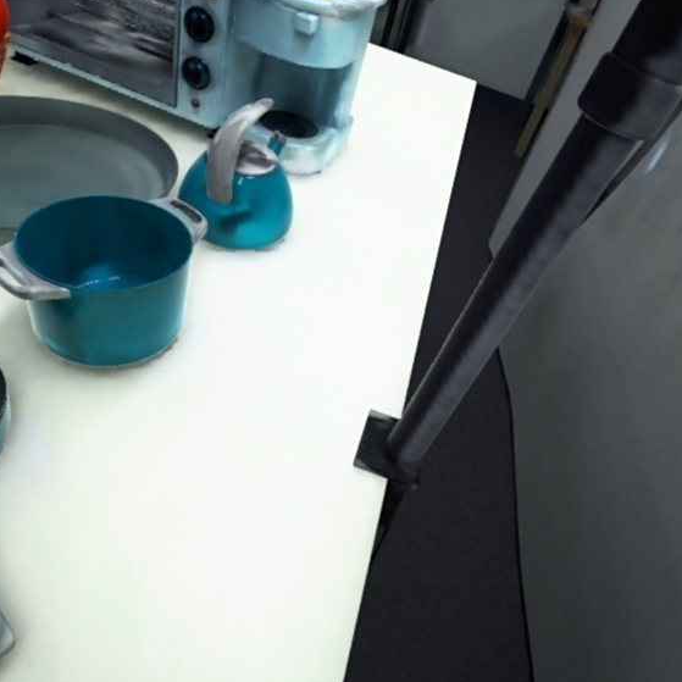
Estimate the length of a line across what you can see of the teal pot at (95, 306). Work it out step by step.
Actual span ≈ 13.2 cm
Opposite edges: (90, 365), (97, 195)
Span in the image = √((97 − 90)² + (365 − 195)²) = 170 px
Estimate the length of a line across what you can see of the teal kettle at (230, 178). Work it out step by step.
Actual span ≈ 12.1 cm
Opposite edges: (220, 126), (245, 250)
Span in the image = √((245 − 220)² + (250 − 126)²) = 126 px
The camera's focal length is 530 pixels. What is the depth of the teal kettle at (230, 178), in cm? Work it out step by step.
Distance from the camera = focal length × actual span ÷ span in the image = 530 × 12.1 ÷ 126 = 50.9 cm
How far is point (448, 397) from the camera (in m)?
0.344
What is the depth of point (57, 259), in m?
0.417
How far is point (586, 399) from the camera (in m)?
1.125
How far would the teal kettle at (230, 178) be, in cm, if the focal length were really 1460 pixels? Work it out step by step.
Distance from the camera = focal length × actual span ÷ span in the image = 1460 × 12.1 ÷ 126 = 140.2 cm
